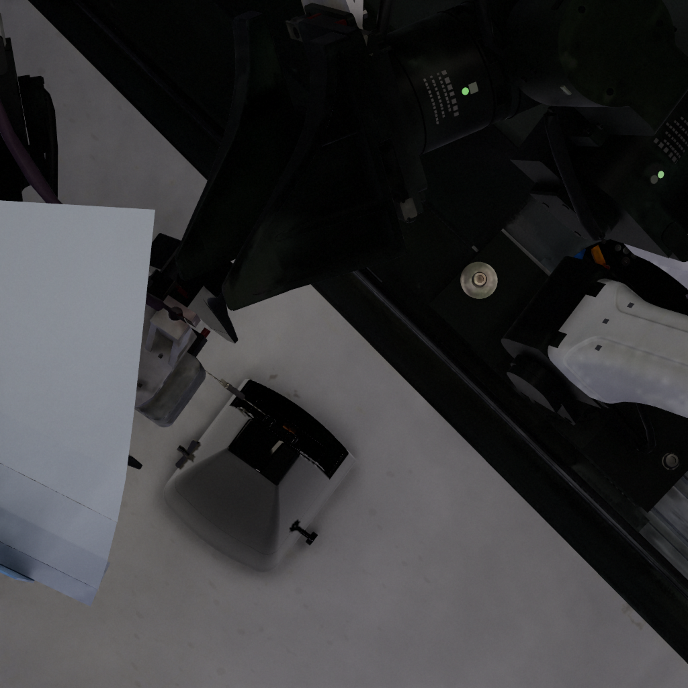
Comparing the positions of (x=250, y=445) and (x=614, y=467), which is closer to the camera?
(x=250, y=445)

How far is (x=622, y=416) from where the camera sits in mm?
1766

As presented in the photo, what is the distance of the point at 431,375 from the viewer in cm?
180.8

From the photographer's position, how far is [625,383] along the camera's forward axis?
62.68 inches

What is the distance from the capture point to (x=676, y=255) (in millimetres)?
1261

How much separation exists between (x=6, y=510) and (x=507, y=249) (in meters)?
0.656

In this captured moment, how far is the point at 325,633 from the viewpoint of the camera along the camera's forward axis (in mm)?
1768

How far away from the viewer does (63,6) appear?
1.829 metres

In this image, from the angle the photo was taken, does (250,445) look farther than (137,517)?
No

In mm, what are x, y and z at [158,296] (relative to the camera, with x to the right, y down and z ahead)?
(-104, -27, 1500)

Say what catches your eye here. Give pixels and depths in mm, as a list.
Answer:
- black metronome (272, 478): 1581 mm

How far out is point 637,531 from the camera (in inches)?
70.55

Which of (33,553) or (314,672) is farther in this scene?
(314,672)

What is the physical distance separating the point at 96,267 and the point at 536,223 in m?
0.676

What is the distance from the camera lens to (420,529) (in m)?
1.782

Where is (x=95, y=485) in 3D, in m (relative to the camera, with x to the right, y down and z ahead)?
(-0.112, 0.064, 1.209)

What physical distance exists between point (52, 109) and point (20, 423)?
0.306m

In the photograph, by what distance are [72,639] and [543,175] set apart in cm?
63.3
